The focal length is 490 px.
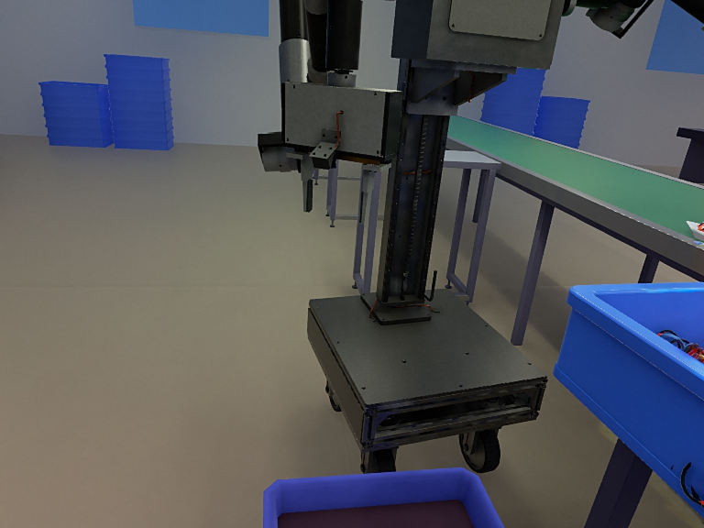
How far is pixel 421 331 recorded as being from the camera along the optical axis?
1419mm

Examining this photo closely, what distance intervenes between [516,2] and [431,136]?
421mm

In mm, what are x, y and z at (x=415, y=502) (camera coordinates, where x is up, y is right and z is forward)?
(-474, 126, 966)

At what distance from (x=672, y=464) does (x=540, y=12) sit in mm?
885

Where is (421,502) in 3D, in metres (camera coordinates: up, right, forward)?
(-0.474, 0.137, 0.967)

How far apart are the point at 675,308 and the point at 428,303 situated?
3.286 ft

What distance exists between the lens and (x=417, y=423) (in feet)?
3.915

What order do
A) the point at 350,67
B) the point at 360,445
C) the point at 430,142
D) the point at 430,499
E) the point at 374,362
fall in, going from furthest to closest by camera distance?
the point at 430,142 → the point at 374,362 → the point at 360,445 → the point at 430,499 → the point at 350,67

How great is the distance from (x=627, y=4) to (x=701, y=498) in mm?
1107

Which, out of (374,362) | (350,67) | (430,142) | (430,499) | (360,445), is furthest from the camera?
(430,142)

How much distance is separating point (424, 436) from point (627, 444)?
29.49 inches

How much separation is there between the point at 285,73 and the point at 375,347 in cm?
74.1

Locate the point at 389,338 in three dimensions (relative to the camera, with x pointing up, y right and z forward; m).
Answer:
(-0.210, 0.104, 1.367)

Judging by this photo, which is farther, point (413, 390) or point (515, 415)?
point (515, 415)

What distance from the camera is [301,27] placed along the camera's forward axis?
900 mm

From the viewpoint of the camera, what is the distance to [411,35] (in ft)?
3.303

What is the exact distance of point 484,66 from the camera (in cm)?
101.2

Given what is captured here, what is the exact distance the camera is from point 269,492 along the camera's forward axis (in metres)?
0.892

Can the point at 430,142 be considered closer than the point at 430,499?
No

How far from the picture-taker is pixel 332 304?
5.034 feet

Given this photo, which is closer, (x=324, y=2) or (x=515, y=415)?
(x=324, y=2)

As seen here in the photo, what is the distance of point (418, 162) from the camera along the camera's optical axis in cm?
131.7

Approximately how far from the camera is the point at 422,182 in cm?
137.9
